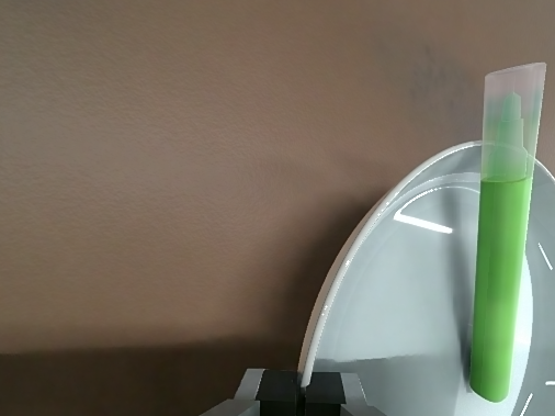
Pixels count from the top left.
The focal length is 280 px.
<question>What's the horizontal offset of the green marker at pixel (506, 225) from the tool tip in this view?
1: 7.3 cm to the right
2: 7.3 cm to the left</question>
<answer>1</answer>
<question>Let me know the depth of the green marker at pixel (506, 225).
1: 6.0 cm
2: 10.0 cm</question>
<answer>2</answer>
